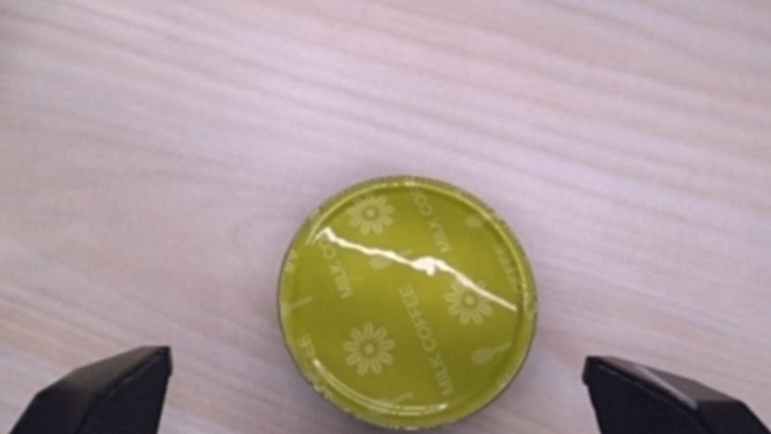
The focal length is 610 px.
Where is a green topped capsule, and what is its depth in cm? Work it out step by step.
Pixel: (454, 329)
Opposite edges: (276, 302), (537, 302)
Size in the image = 537 - 276 = 261 px
Real size: about 5.3 cm
Distance = focal length * real size / size in the image = 610 * 5.3 / 261 = 12.4 cm
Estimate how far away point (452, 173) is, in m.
0.172
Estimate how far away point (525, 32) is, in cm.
18.5
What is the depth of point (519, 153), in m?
0.174
